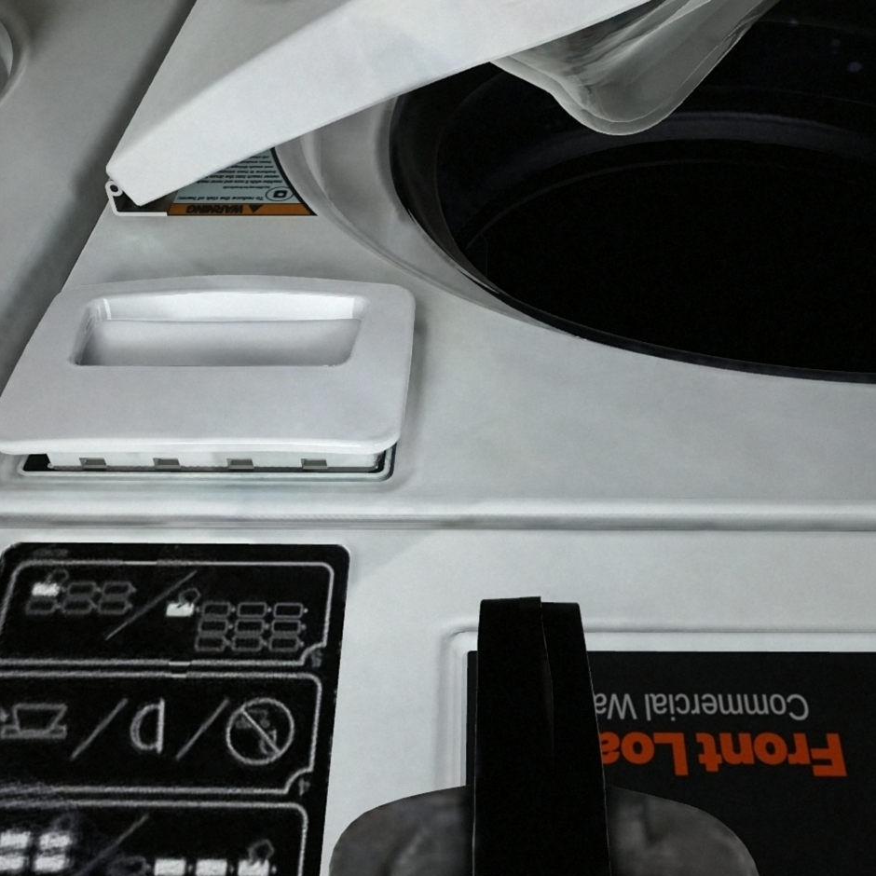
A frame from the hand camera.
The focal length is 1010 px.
horizontal and vertical fingertip correction for the spot at <852, 711>:
9.9 centimetres right, 12.2 centimetres down
the spot at <130, 306> side relative to gripper (left/right):
left
fingertips to the spot at <852, 711> along approach axis:
12.2 centimetres
fingertip plane to the spot at <130, 306>:
27.4 centimetres
